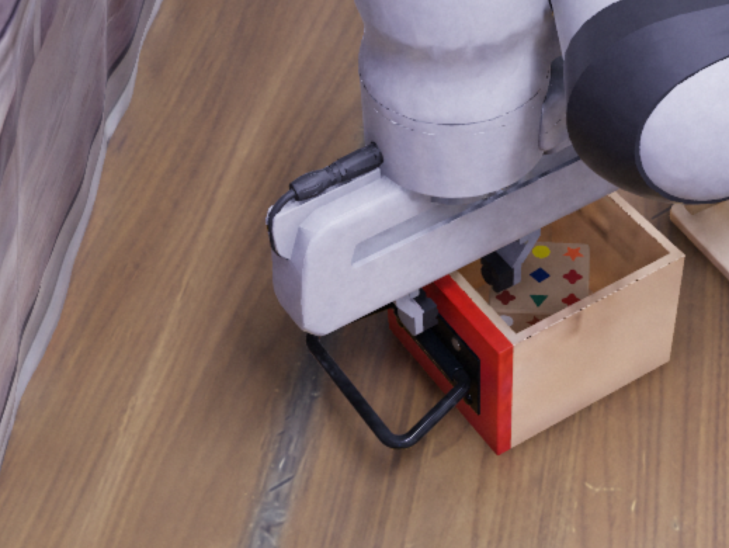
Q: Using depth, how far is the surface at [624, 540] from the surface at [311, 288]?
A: ~22.3 cm
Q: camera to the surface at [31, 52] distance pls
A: ~71.4 cm
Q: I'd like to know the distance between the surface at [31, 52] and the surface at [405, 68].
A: ~19.6 cm
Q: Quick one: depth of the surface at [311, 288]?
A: ~69.7 cm
